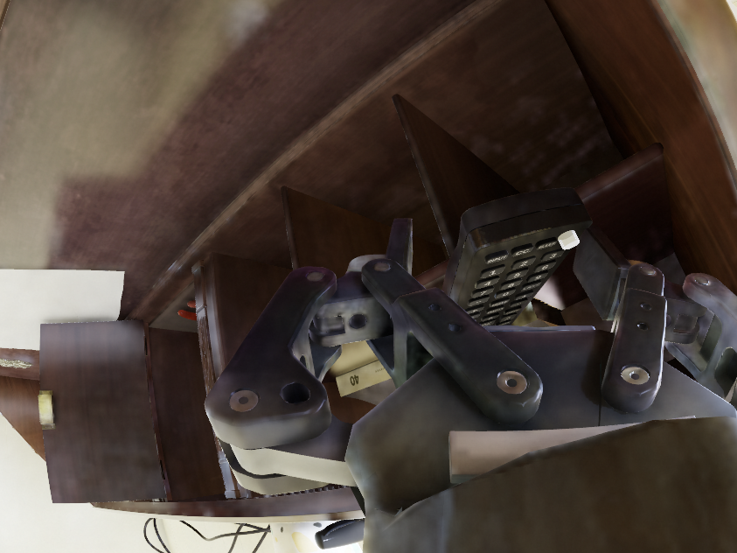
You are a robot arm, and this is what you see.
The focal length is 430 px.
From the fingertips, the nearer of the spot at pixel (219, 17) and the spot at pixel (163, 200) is the spot at pixel (219, 17).
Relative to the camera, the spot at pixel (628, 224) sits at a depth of two hundred forty-nine millimetres.
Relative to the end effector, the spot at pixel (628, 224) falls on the right.
